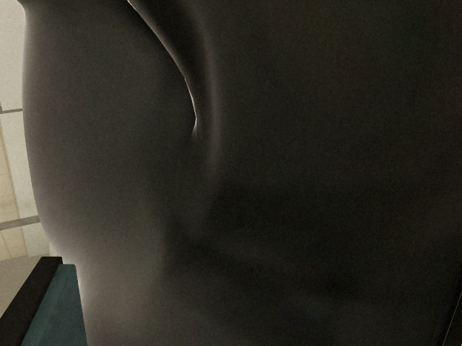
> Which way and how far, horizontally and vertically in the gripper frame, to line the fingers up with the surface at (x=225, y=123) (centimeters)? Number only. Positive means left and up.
[+1.1, +3.6]
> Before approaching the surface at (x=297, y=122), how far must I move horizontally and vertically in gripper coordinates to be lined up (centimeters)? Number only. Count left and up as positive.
[-0.3, +4.3]
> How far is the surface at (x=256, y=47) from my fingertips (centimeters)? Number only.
5.7
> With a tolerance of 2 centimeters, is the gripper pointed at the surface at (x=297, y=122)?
No.
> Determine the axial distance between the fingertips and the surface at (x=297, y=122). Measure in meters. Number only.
0.005
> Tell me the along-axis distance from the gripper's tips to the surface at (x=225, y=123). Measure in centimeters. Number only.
2.2
